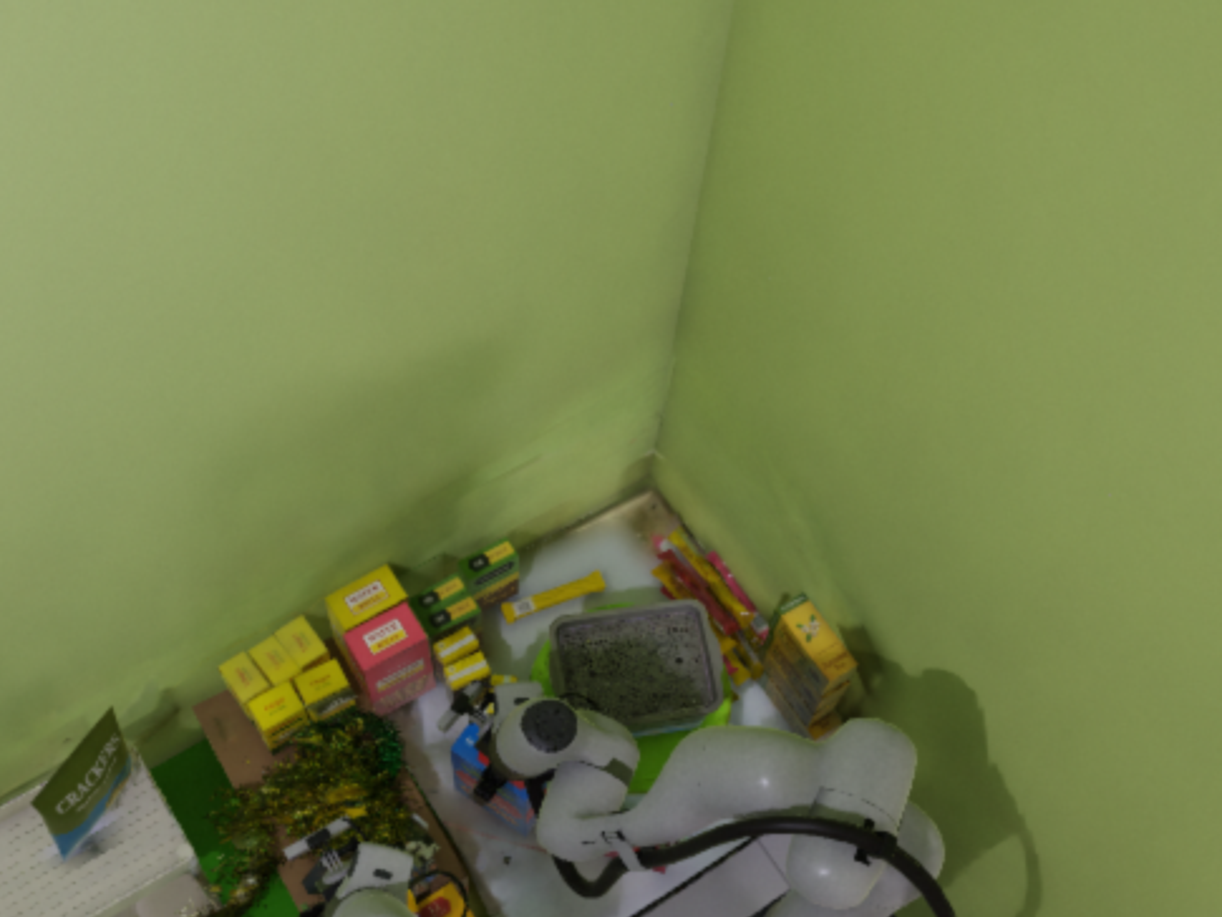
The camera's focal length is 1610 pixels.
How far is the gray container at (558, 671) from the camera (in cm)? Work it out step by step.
Actual size ≈ 26.1 cm
Opposite edges: (549, 675), (720, 654)
Apparent size = √((720 - 549)² + (675 - 654)²) = 172 px
Depth = focal length · actual size / apparent size = 1610 · 26.1 / 172 = 244.3 cm
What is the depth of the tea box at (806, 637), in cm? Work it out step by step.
Actual size ≈ 14.8 cm
Opposite edges: (782, 604), (841, 683)
Apparent size = √((841 - 782)² + (683 - 604)²) = 99 px
Depth = focal length · actual size / apparent size = 1610 · 14.8 / 99 = 240.7 cm
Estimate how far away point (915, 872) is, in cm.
180.6
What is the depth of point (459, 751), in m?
2.32
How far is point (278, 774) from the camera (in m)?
2.31
